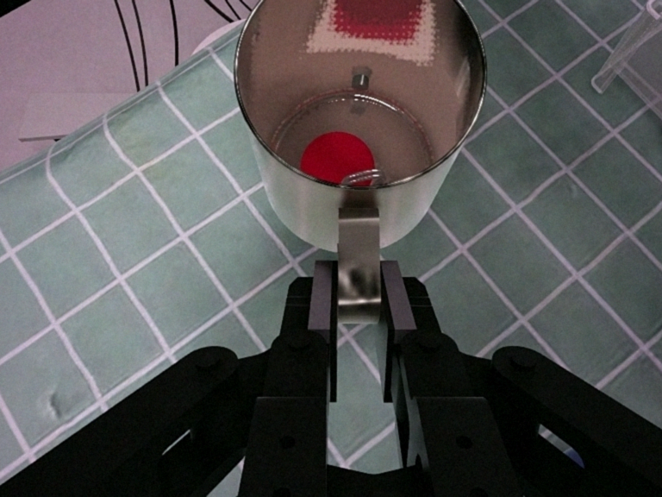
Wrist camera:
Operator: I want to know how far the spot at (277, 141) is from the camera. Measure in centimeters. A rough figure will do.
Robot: 20 centimeters.
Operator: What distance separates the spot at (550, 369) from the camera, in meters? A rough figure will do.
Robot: 0.10 meters.
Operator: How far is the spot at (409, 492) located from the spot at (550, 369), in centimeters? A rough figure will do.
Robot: 4 centimeters.
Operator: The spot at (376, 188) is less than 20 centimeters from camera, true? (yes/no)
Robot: Yes.
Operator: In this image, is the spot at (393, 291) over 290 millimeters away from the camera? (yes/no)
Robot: No.
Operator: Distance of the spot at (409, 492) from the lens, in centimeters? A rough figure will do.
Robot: 7 centimeters.
